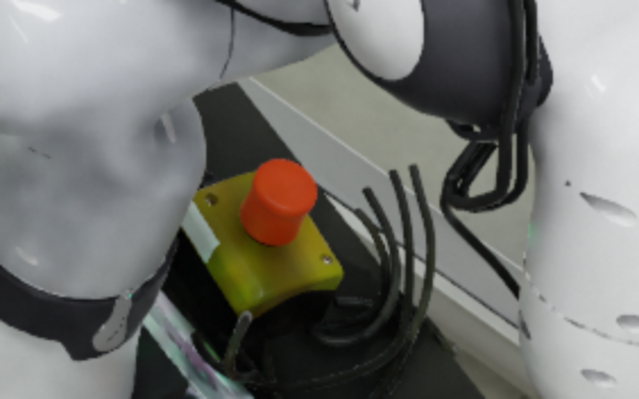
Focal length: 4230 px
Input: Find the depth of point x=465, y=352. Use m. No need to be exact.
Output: approx. 3.6 meters
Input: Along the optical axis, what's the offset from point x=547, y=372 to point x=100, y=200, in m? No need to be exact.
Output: approx. 0.3 meters
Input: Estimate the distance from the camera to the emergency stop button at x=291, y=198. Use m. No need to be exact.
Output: approx. 2.4 meters
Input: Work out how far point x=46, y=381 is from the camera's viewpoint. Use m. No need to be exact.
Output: approx. 2.2 meters
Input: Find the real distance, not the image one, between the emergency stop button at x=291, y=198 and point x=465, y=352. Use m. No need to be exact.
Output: approx. 1.3 meters
